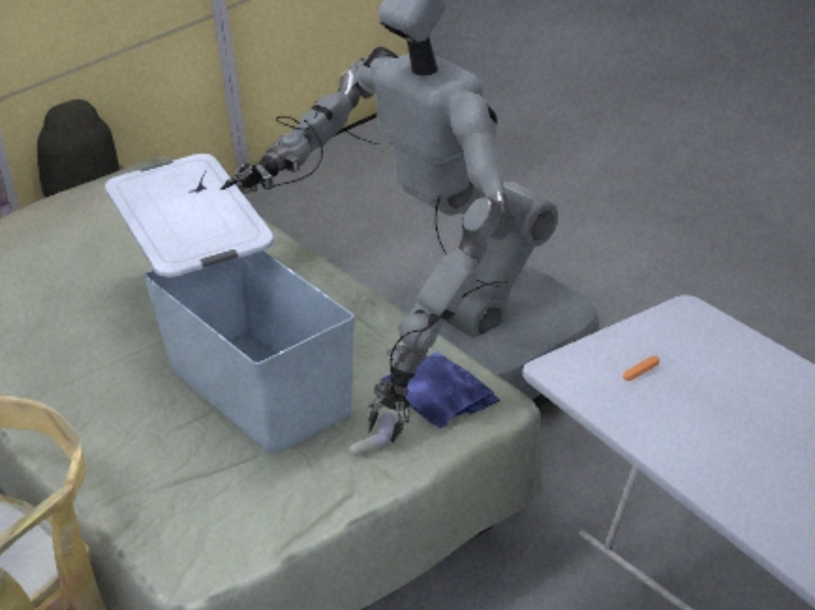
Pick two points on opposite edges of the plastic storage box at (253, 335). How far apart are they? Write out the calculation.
True size ≈ 44.4 cm
Endpoints: (202, 395), (302, 279)
Apparent size = √((302 - 202)² + (395 - 279)²) = 153 px
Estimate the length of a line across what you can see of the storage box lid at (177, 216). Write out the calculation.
True size ≈ 35.2 cm
Endpoints: (129, 231), (244, 197)
Apparent size = √((244 - 129)² + (231 - 197)²) = 120 px
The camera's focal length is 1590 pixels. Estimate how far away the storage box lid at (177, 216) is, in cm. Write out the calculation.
Depth = focal length · true size / apparent size = 1590 · 35.2 / 120 = 466.4 cm
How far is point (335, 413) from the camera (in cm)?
435.6
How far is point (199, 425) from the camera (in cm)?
442.3
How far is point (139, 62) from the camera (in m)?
5.914
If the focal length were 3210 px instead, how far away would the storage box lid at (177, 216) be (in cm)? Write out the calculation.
Depth = focal length · true size / apparent size = 3210 · 35.2 / 120 = 941.6 cm
